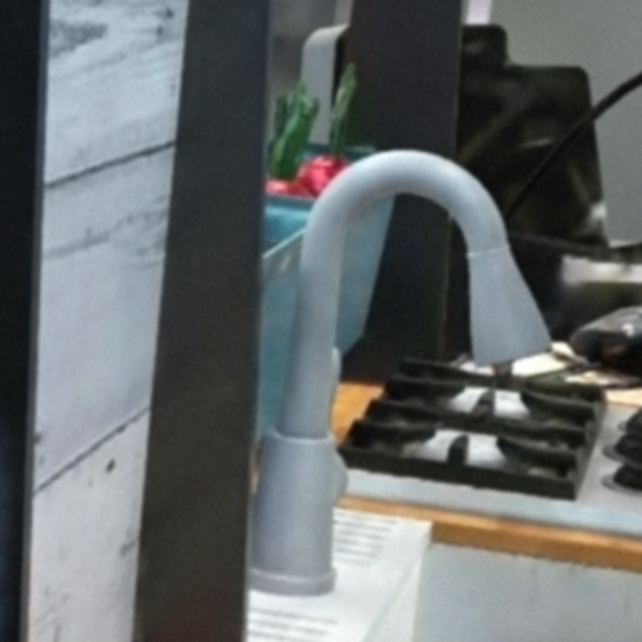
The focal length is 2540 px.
The toy radish seen at (292, 126) to pixel (52, 564), how far?
1. 60.2 centimeters 2. 32.6 centimeters
1
So how much further back is the toy radish seen at (292, 126) than pixel (178, 214), then?
1. 97.7 centimeters 2. 45.2 centimeters 3. 20.9 centimeters 4. 211.2 centimeters
2
How distant is pixel (602, 452) from pixel (145, 580)?
1. 52.5 centimeters 2. 27.3 centimeters
1
